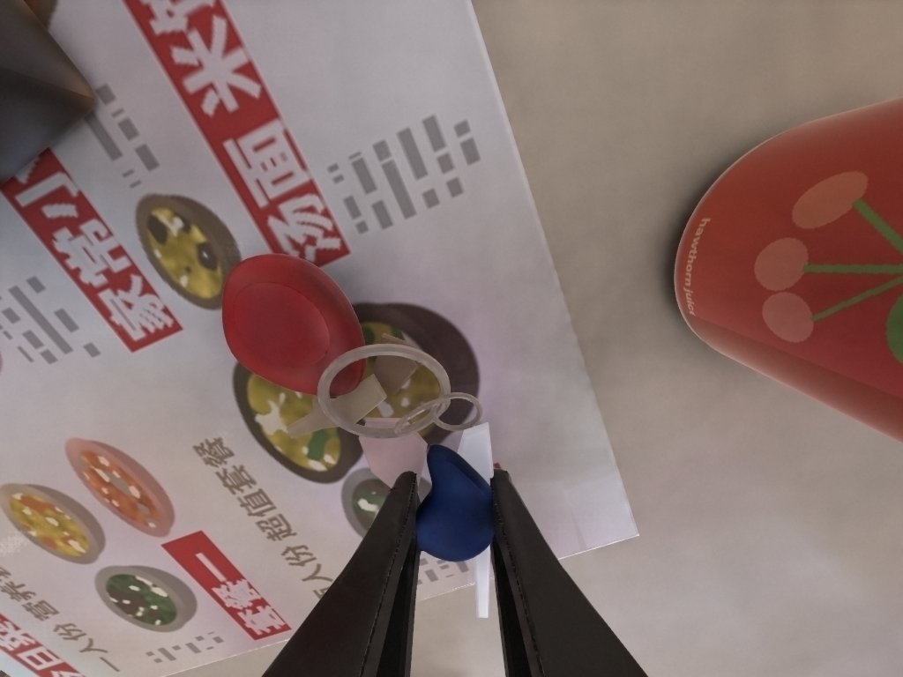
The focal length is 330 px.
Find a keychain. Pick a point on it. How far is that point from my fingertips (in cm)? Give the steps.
Where the fingertips would meet: at (453, 485), depth ≈ 9.4 cm
Keychain: at (296, 350), depth ≈ 7.8 cm
Ahead = object depth - fingertip depth = 7.8 - 9.4 = -1.6 cm
Right of the fingertips ≈ -3.8 cm
Down from the fingertips ≈ -4.0 cm
Total distance = √(ahead² + right² + down²) = √((-1.6)² + (-3.8)² + (-4.0)²) = 5.7 cm
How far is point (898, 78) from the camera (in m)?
0.08
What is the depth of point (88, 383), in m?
0.11
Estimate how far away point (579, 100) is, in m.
0.08
